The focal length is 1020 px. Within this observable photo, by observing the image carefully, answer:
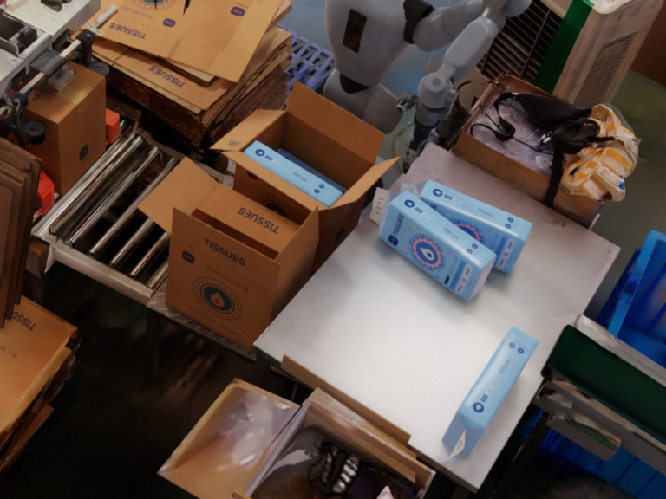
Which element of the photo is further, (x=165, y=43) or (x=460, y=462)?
(x=165, y=43)

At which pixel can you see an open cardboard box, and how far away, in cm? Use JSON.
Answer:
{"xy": [585, 207], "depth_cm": 325.5}

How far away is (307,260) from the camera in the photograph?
10.033 ft

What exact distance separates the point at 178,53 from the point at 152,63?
0.098 meters

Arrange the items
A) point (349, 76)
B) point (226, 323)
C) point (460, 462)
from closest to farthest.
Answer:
point (460, 462) → point (226, 323) → point (349, 76)

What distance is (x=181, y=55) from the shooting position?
11.708ft

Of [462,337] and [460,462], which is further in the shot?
[462,337]

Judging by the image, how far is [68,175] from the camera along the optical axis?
10.969 feet

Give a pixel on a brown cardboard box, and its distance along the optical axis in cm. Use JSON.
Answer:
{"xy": [218, 240], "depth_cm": 285.0}

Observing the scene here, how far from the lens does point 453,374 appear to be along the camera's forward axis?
2.828m

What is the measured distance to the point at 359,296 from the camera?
2944 mm

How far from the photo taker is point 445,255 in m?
2.935

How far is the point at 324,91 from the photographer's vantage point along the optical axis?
348.0 centimetres

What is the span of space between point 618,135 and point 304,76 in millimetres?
1632

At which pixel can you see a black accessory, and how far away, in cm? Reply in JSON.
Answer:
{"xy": [578, 136], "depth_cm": 327.4}

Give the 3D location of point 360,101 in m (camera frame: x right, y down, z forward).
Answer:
(0.092, -0.496, 3.427)

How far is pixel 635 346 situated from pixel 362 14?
179.5cm

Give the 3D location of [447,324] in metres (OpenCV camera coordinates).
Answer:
(0.330, 0.216, 2.935)

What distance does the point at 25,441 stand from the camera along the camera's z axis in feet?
10.452

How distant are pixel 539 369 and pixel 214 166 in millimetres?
1503
